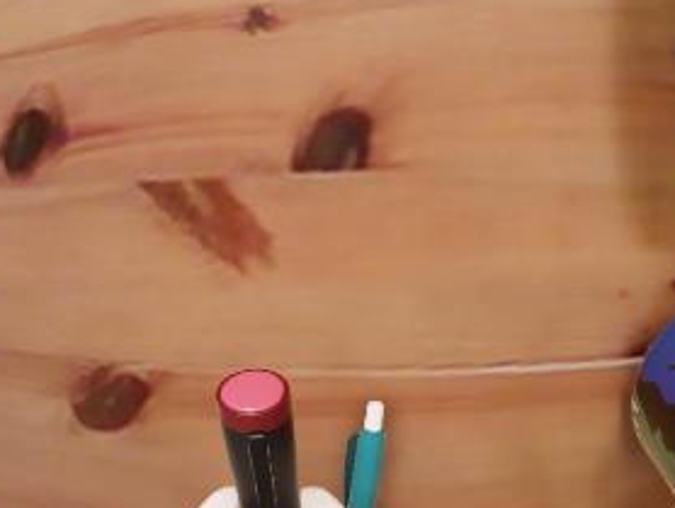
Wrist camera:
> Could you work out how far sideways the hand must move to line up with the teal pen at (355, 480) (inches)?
0.6 inches right
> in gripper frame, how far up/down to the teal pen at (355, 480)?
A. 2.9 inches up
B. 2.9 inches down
B.
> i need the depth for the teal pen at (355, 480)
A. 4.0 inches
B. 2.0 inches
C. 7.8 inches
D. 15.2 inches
C.
